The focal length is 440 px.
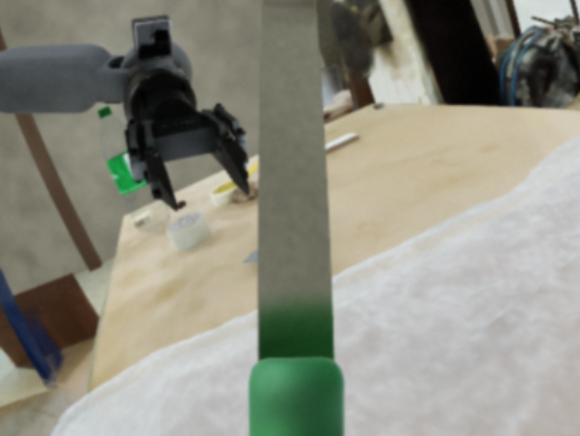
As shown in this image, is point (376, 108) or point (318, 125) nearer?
point (318, 125)

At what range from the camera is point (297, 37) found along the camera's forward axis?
5.51 inches

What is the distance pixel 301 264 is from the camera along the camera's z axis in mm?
124

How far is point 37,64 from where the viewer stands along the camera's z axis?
441mm

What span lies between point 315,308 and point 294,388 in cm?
2.5

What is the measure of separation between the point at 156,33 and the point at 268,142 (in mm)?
374

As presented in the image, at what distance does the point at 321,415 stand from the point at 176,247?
0.767m

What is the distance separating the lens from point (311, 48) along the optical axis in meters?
0.139

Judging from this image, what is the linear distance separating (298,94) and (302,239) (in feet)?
0.150

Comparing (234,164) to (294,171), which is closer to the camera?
(294,171)

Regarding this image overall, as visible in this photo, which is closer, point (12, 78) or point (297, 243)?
point (297, 243)

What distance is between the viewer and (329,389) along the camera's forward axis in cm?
10.2

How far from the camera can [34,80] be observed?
0.449 m

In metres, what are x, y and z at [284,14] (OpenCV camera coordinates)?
(-0.002, -0.070, 0.142)

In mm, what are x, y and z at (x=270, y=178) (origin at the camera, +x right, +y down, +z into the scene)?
(-6, -12, 129)

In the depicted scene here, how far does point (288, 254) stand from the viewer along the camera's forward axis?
124 millimetres

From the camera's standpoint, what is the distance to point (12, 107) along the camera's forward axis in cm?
46.3

